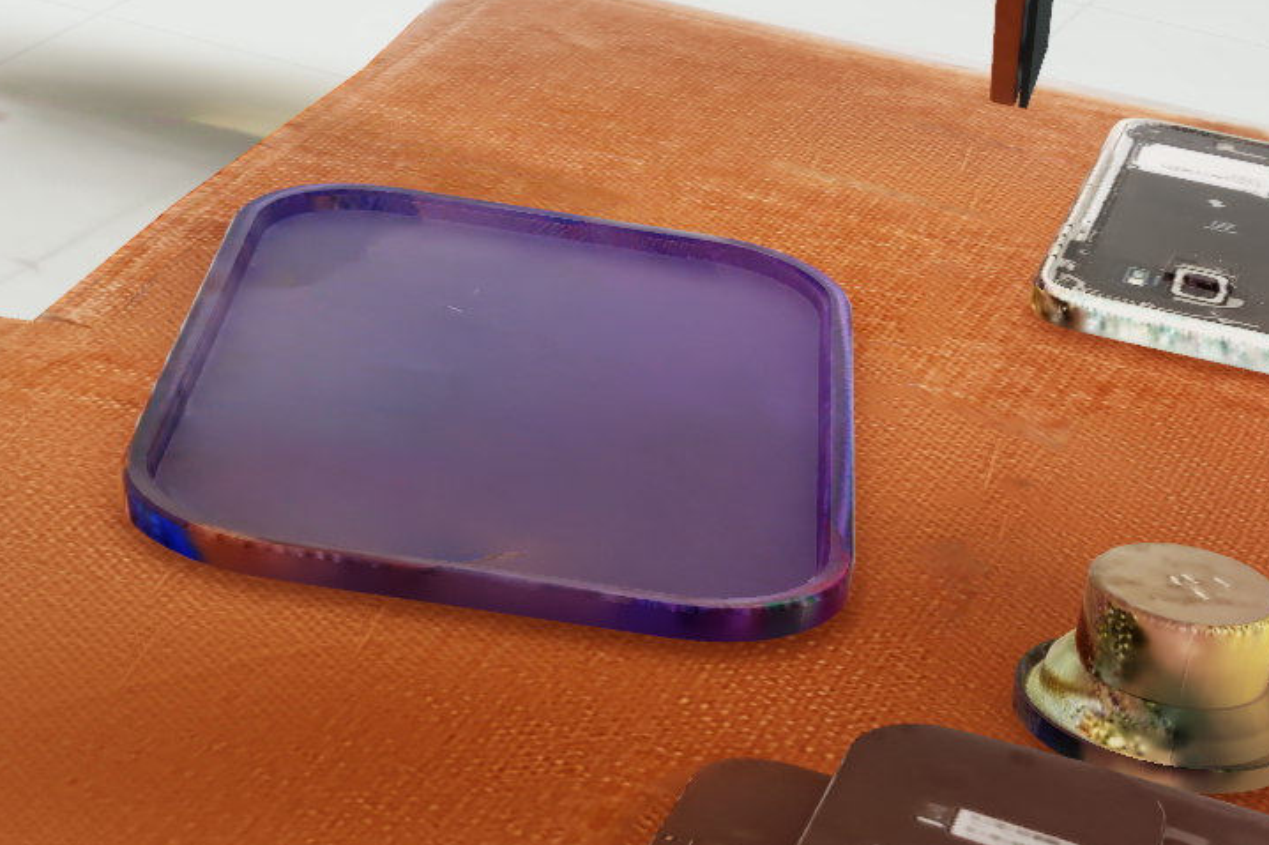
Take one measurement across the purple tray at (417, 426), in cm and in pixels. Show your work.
Actual span ≈ 14.3 cm
Edge pixels: (166, 358), (853, 459)
Span in the image = sqrt((853 - 166)^2 + (459 - 358)^2) = 694 px
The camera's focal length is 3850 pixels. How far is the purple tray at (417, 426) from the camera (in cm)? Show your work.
Distance = focal length * actual span / span in the image = 3850 * 14.3 / 694 = 79.3 cm
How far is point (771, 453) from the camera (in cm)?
79.7
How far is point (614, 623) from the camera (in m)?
0.721
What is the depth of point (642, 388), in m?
0.821
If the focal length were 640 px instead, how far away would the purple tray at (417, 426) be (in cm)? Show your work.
Distance = focal length * actual span / span in the image = 640 * 14.3 / 694 = 13.2 cm
